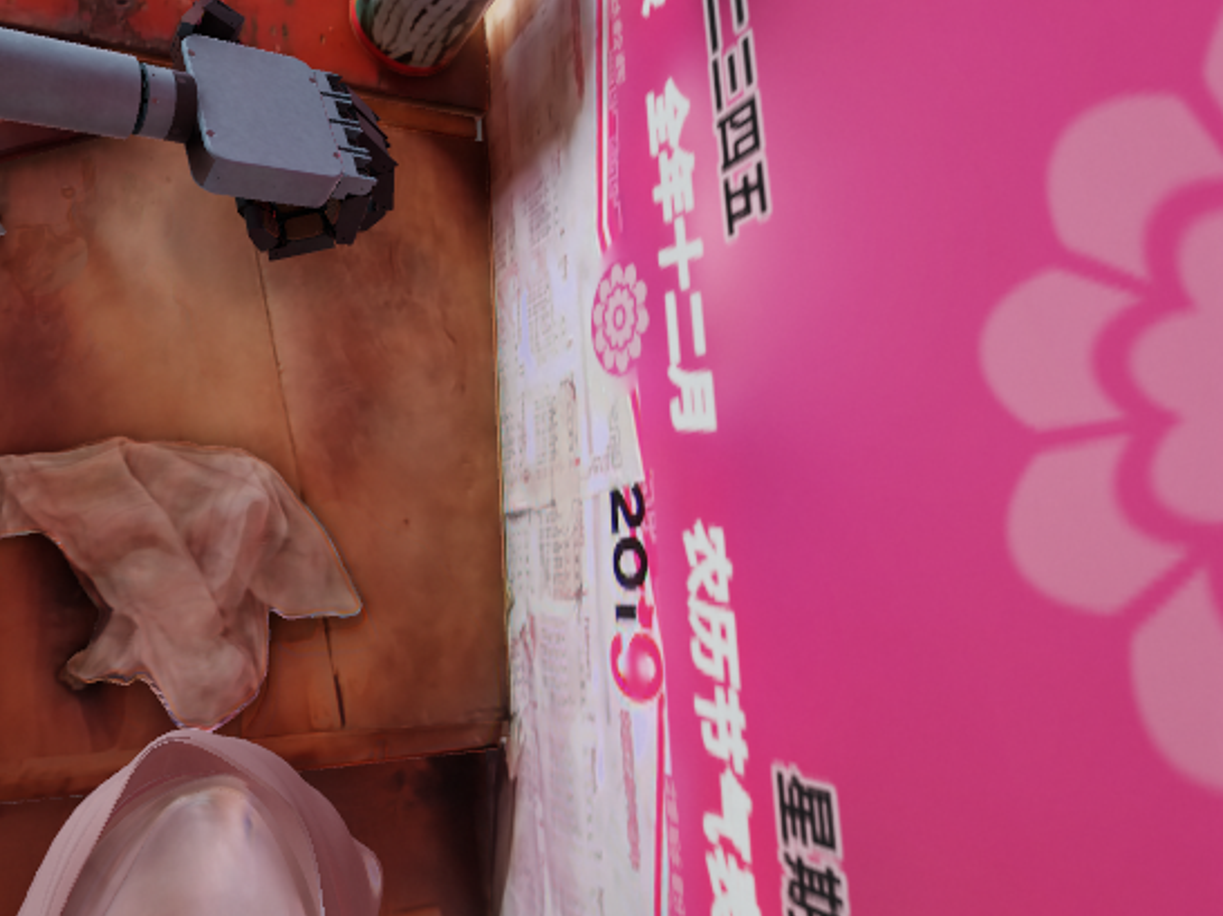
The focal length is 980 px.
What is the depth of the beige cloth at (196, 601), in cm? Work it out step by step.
Physical size ~ 20.3 cm
Opposite edges: (98, 440), (255, 698)
Size in pixels = sqrt((255 - 98)**2 + (698 - 440)**2) = 302 px
Depth = focal length * physical size / size in pixels = 980 * 20.3 / 302 = 65.9 cm
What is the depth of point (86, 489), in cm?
63.5
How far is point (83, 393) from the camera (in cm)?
67.5
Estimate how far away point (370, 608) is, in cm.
71.8
